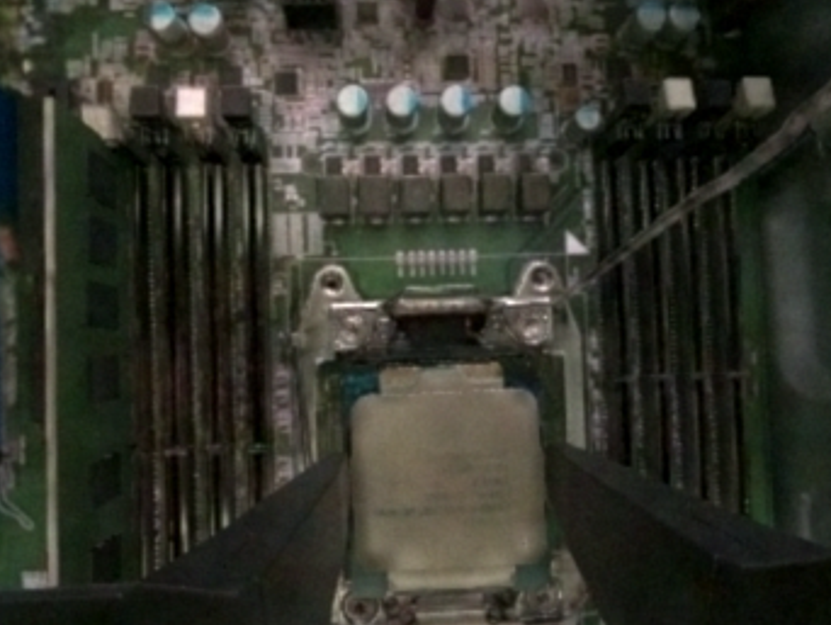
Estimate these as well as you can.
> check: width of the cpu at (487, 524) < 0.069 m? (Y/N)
Y.
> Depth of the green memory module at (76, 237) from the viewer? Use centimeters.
9.8 cm.
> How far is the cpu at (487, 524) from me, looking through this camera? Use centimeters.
10.6 cm.
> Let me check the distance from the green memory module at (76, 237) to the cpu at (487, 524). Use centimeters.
10.5 cm.
